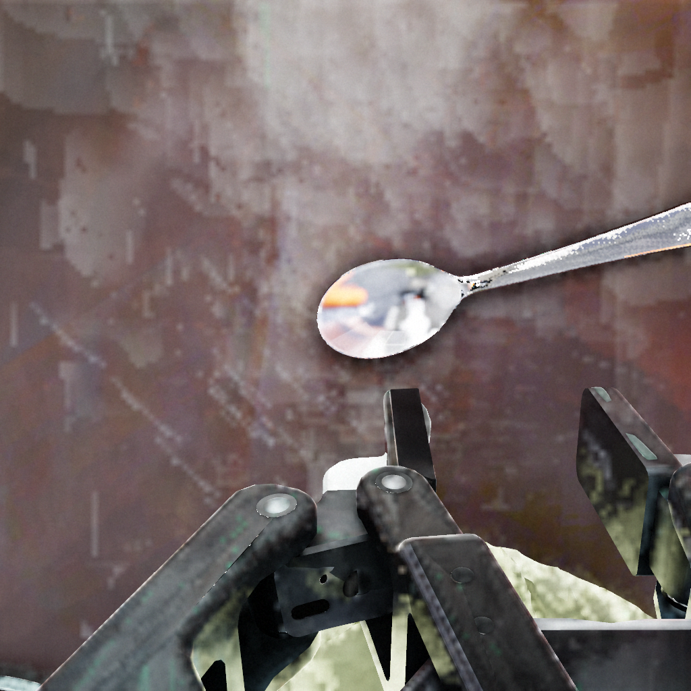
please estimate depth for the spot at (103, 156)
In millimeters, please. approx. 251 millimeters
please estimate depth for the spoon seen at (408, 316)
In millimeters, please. approx. 253 millimeters
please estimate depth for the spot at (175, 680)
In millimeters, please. approx. 83 millimeters
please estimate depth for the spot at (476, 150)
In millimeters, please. approx. 251 millimeters
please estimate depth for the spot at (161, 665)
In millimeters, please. approx. 85 millimeters
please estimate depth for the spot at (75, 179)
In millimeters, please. approx. 252 millimeters
